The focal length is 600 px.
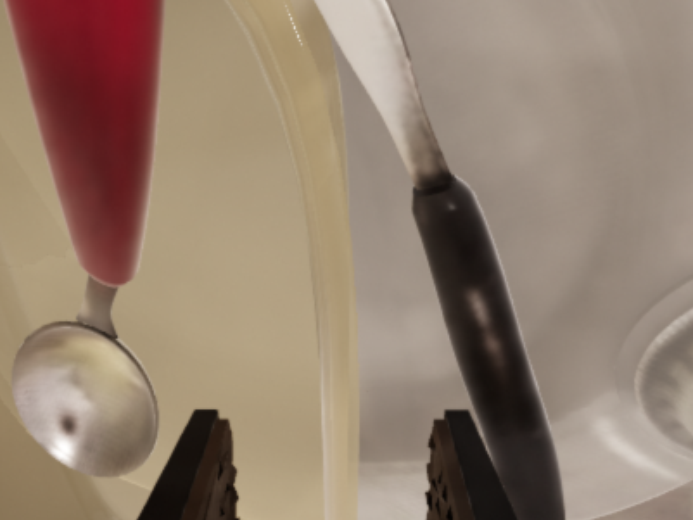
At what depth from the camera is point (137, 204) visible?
0.258ft

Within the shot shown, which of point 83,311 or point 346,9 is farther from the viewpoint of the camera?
point 83,311

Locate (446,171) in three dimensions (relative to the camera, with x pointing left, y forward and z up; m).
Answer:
(-0.015, 0.089, 0.013)

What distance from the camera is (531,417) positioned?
118 millimetres

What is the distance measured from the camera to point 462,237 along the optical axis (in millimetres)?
92

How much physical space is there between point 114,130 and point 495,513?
6.6cm

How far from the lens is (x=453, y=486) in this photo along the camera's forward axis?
0.282 feet

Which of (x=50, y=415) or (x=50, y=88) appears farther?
(x=50, y=415)

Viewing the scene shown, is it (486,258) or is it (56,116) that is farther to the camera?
(486,258)

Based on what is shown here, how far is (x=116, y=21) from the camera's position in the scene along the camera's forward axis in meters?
0.048

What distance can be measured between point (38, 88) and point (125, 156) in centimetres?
1.1

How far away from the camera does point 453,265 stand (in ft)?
0.316

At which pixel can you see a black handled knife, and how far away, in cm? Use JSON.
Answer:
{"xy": [474, 306], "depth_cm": 10.1}

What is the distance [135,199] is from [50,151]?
0.011m

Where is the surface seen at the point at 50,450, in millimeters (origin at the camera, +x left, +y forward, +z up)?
(80, 165, -51)

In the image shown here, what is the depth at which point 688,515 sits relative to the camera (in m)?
0.187

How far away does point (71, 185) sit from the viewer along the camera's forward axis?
7.7 cm

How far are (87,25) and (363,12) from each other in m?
0.039
